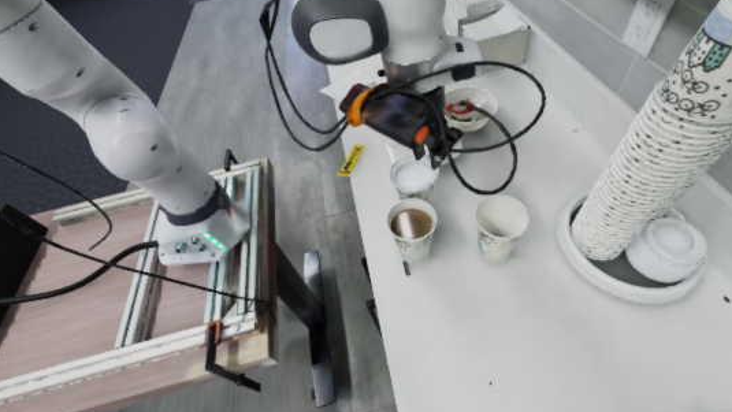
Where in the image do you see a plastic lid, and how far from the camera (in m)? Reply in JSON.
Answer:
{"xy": [675, 248], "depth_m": 0.506}

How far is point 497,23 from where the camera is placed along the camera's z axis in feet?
3.076

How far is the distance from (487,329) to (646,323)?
0.818 ft

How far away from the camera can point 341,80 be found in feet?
3.531

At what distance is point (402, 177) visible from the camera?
656 millimetres

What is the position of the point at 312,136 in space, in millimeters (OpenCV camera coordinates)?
(-338, -476, 2260)

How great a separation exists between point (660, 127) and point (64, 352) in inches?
46.39

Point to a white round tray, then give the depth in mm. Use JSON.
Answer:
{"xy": [627, 285], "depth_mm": 525}

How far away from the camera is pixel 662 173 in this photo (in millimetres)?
395

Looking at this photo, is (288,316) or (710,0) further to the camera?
(288,316)

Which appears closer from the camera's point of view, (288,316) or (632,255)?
(632,255)

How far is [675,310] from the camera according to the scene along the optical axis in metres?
0.520

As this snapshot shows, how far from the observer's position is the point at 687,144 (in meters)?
0.356

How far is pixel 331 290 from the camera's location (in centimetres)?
158.8

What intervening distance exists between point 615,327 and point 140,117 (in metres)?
0.822

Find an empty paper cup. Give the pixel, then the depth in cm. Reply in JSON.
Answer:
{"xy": [495, 240], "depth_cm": 54.6}

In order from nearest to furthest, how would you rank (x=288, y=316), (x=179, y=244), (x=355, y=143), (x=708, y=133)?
(x=708, y=133)
(x=179, y=244)
(x=355, y=143)
(x=288, y=316)

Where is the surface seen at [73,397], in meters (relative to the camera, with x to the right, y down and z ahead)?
(-0.586, 0.384, 0.757)

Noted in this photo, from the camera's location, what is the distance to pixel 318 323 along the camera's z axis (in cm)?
132.9

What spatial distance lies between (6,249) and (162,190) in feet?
2.005
